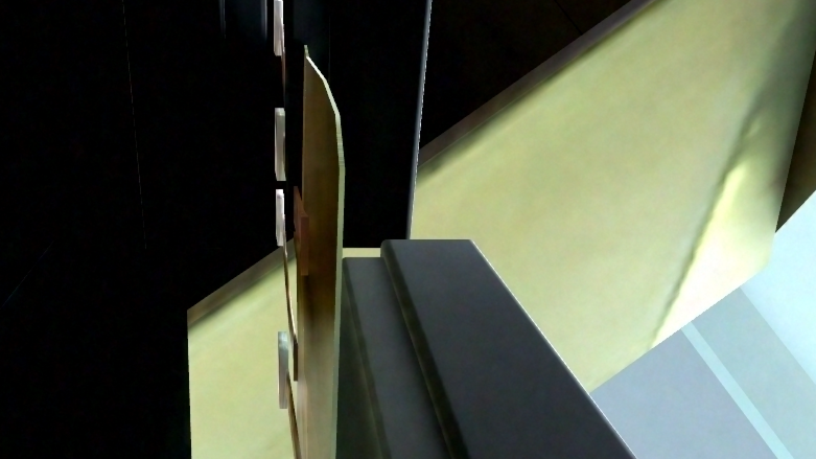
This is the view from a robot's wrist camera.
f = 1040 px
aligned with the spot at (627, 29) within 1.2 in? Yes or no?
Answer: No
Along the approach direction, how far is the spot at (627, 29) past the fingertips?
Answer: Only counting the approach direction, the spot at (627, 29) is forward of the fingertip plane by 14.3 cm.
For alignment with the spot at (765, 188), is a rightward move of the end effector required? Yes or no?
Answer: Yes
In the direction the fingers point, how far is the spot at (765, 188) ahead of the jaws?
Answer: The along-axis distance from the fingertips to the spot at (765, 188) works out to 23.3 cm.
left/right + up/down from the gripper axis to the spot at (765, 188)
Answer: The alignment correction needed for the spot at (765, 188) in the gripper's frame is 14.8 cm right and 4.0 cm down.
